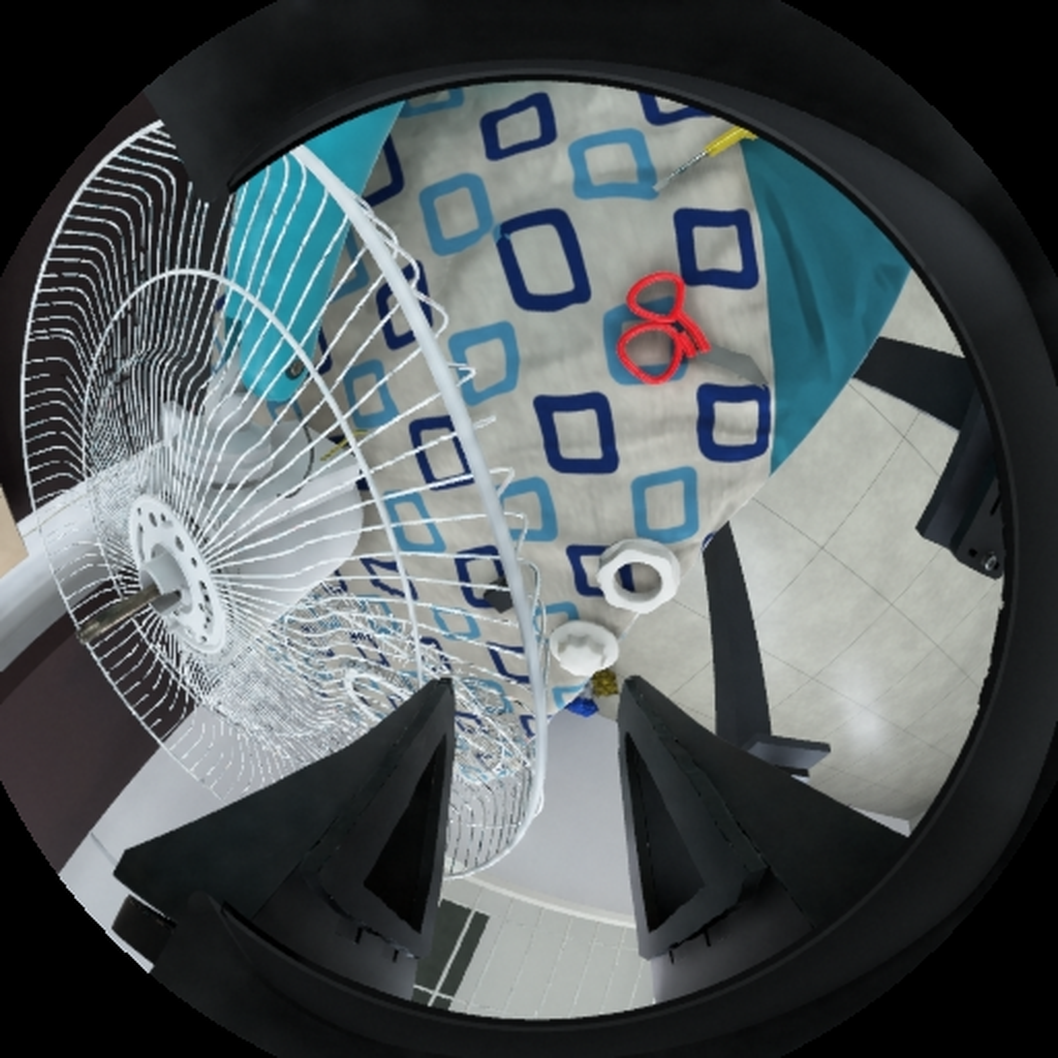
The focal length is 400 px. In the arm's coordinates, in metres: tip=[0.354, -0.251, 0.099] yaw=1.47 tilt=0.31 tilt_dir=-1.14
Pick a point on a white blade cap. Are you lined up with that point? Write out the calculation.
White blade cap: pixel (573, 637)
Spot straight below the gripper: (611, 459)
Gap right in the picture ≈ -0.016 m
Gap up in the picture ≈ -0.142 m
Picture right, in the arm's axes = (cos(yaw), sin(yaw)) = (cos(1.47), sin(1.47)) = (0.101, 0.995)
Picture up, in the arm's axes = (-sin(yaw), cos(yaw)) = (-0.995, 0.101)
Move = gap right × picture right + gap up × picture up = -0.016 × (0.101, 0.995) + (-0.142) × (-0.995, 0.101) = (0.140, -0.030) m
New position = tip + move = (0.354, -0.251) + (0.140, -0.030) = (0.494, -0.281) m
Length of the move = √(0.140² + (-0.030)²) = 0.143 m
Lined up (within 0.02 m)? 0.143 ≥ 0.02, so no
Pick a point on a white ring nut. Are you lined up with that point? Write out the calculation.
White ring nut: pixel (604, 569)
Spot straight below the gripper: (611, 459)
Gap right in the picture ≈ 0.002 m
Gap up in the picture ≈ -0.072 m
Picture right, in the arm's axes = (cos(yaw), sin(yaw)) = (cos(1.47), sin(1.47)) = (0.101, 0.995)
Picture up, in the arm's axes = (-sin(yaw), cos(yaw)) = (-0.995, 0.101)
Move = gap right × picture right + gap up × picture up = 0.002 × (0.101, 0.995) + (-0.072) × (-0.995, 0.101) = (0.072, -0.005) m
New position = tip + move = (0.354, -0.251) + (0.072, -0.005) = (0.426, -0.256) m
Length of the move = √(0.072² + (-0.005)²) = 0.072 m
Lined up (within 0.02 m)? 0.072 ≥ 0.02, so no
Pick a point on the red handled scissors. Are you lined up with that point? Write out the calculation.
Red handled scissors: pixel (749, 366)
Spot straight below the gripper: (611, 459)
Gap right in the picture ≈ 0.071 m
Gap up in the picture ≈ 0.063 m
Picture right, in the arm's axes = (cos(yaw), sin(yaw)) = (cos(1.47), sin(1.47)) = (0.101, 0.995)
Picture up, in the arm's axes = (-sin(yaw), cos(yaw)) = (-0.995, 0.101)
Move = gap right × picture right + gap up × picture up = 0.071 × (0.101, 0.995) + 0.063 × (-0.995, 0.101) = (-0.056, 0.077) m
New position = tip + move = (0.354, -0.251) + (-0.056, 0.077) = (0.298, -0.174) m
Length of the move = √((-0.056)² + 0.077²) = 0.095 m
Lined up (within 0.02 m)? 0.095 ≥ 0.02, so no
